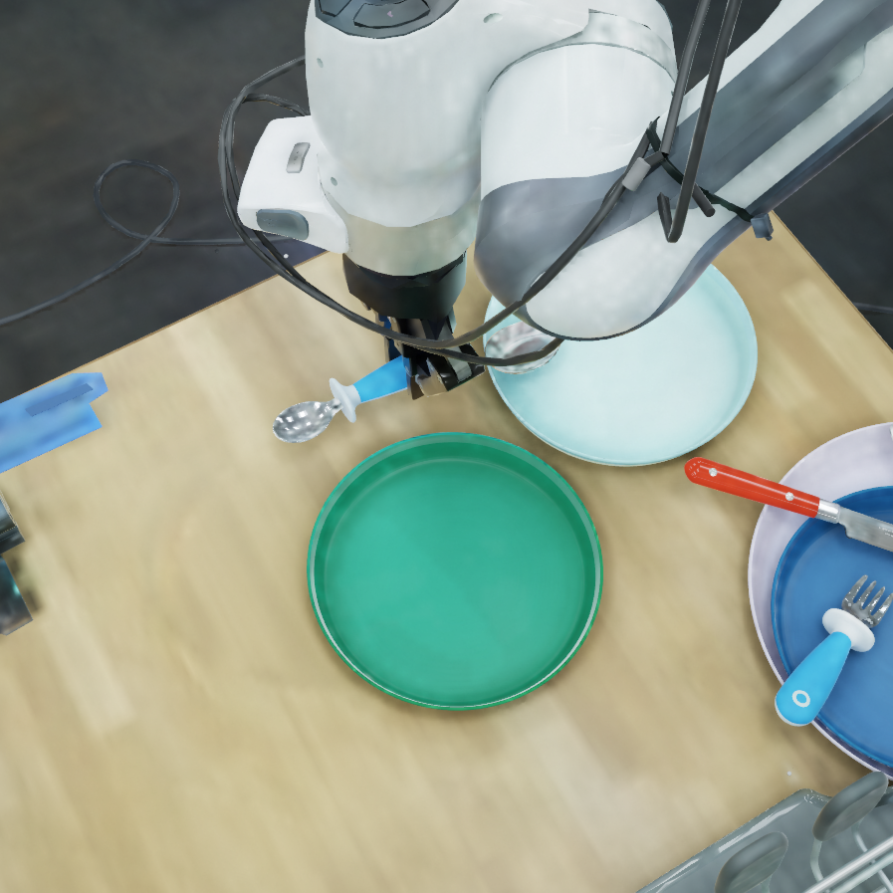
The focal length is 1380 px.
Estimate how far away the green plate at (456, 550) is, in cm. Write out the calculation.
Real span ≈ 18.6 cm
Edges: (306, 571), (603, 571)
Span in the image = 603 - 306 = 297 px
Depth = focal length * real span / span in the image = 1380 * 18.6 / 297 = 86.4 cm
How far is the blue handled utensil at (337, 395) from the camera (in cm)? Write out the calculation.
Real span ≈ 2.9 cm
Edges: (331, 378), (347, 419)
Span in the image = sqrt((347 - 331)^2 + (419 - 378)^2) = 44 px
Depth = focal length * real span / span in the image = 1380 * 2.9 / 44 = 91.0 cm
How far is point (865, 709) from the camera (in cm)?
82.6
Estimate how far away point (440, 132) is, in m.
0.64
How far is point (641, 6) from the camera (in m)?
0.64
